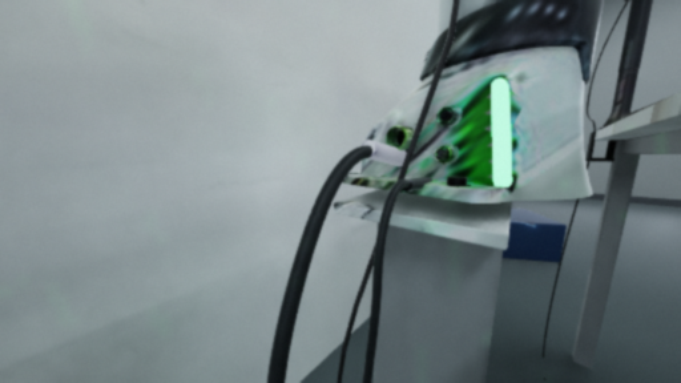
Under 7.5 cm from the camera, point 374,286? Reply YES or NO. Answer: NO
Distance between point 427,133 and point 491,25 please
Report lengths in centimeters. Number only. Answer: 8.3
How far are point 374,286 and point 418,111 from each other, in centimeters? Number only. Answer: 15.4
